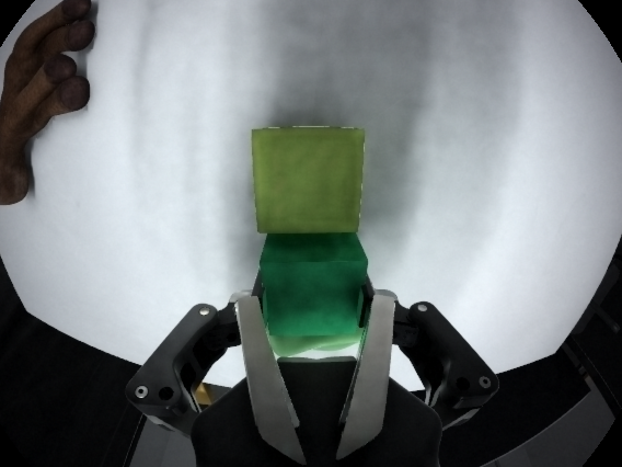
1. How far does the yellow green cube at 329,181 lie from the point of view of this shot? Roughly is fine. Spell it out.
Twelve centimetres
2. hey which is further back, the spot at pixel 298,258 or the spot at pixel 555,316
The spot at pixel 555,316
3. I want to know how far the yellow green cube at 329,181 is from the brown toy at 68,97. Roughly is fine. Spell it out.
Twenty-two centimetres
